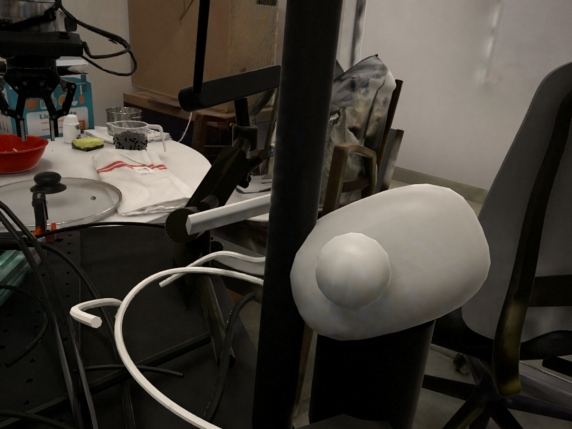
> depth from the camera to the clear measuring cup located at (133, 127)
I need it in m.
1.25
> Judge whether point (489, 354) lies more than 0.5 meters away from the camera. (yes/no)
Yes
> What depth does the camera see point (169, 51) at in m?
1.84
